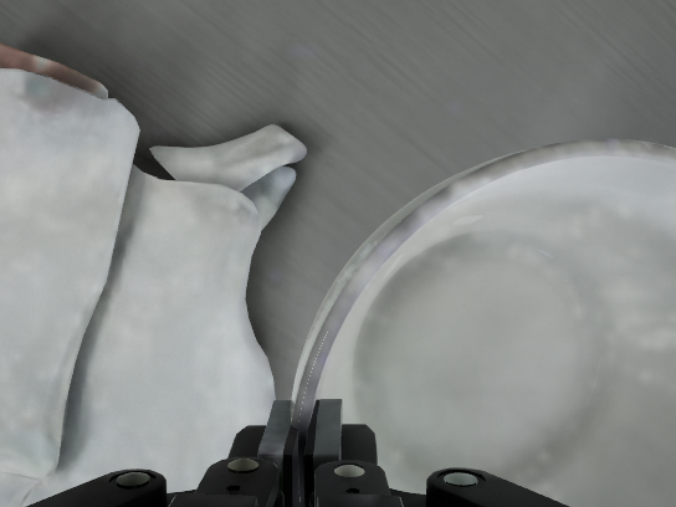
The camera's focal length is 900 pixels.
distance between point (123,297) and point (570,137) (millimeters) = 190
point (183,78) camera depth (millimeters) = 337
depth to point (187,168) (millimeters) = 331
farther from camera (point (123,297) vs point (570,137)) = point (570,137)
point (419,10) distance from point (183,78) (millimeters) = 95
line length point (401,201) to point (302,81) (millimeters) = 61
